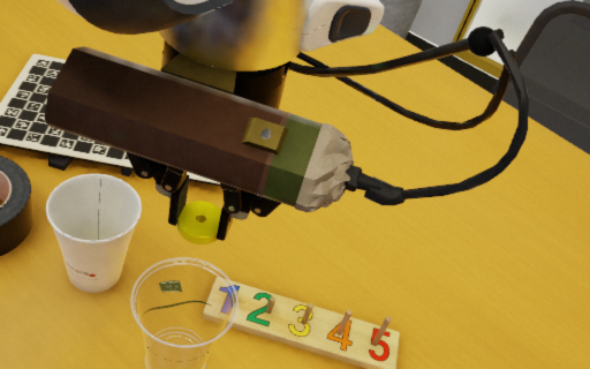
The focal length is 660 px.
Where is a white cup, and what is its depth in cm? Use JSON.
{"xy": [107, 217], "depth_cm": 70.6}
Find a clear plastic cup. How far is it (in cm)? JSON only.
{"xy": [178, 319], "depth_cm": 67.4}
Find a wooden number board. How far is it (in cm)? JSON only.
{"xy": [307, 319], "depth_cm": 71.0}
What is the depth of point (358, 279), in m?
0.790
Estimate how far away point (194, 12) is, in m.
0.251
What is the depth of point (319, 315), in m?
0.729
